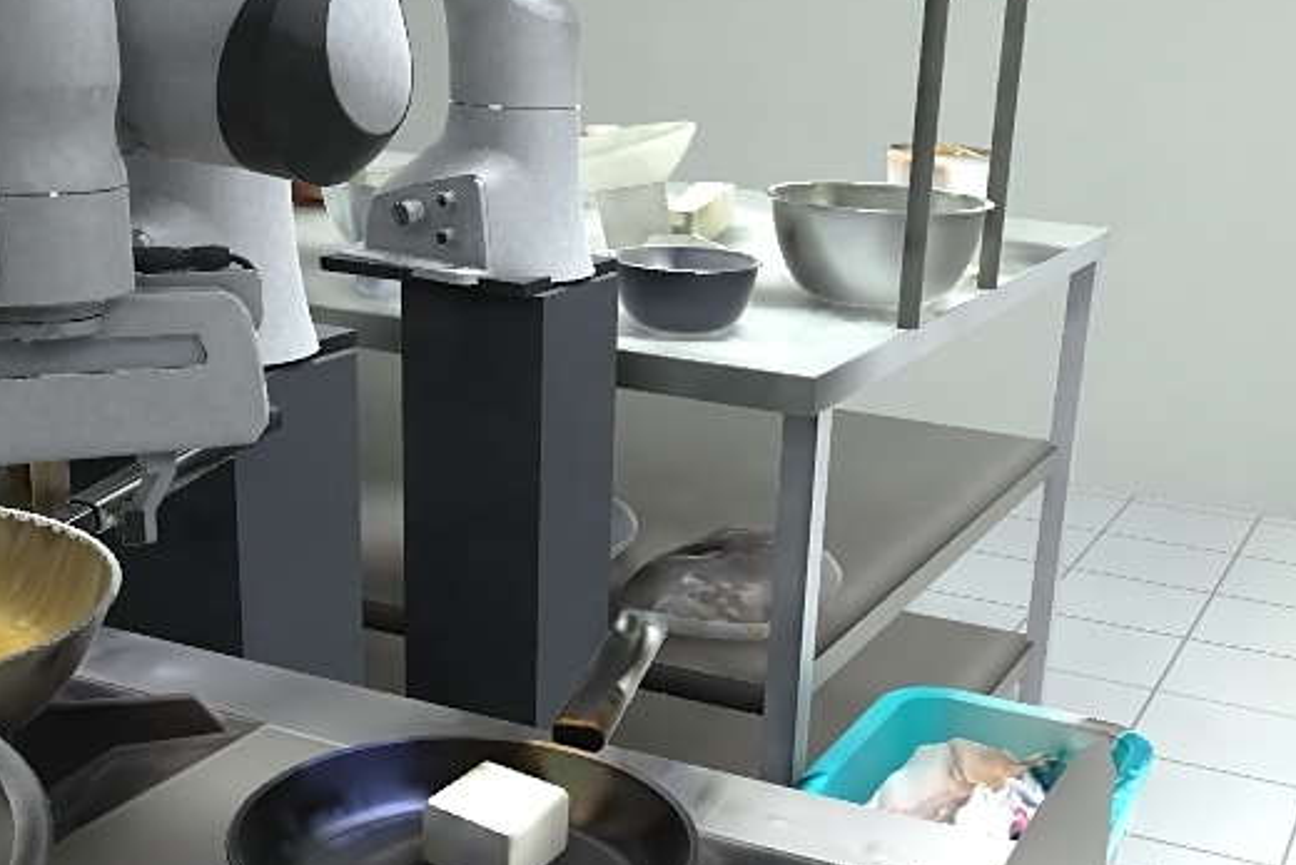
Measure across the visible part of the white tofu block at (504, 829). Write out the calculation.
Actual size ≈ 6.0 cm
Opposite edges: (433, 797), (557, 854)
Size in the image = √((557 − 433)² + (854 − 797)²) = 136 px
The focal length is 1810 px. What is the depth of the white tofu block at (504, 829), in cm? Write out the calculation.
Depth = focal length × actual size / size in the image = 1810 × 6.0 / 136 = 79.9 cm
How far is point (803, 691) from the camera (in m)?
1.787
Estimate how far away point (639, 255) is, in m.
1.847
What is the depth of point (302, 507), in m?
1.256
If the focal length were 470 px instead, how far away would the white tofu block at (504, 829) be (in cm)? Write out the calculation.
Depth = focal length × actual size / size in the image = 470 × 6.0 / 136 = 20.7 cm
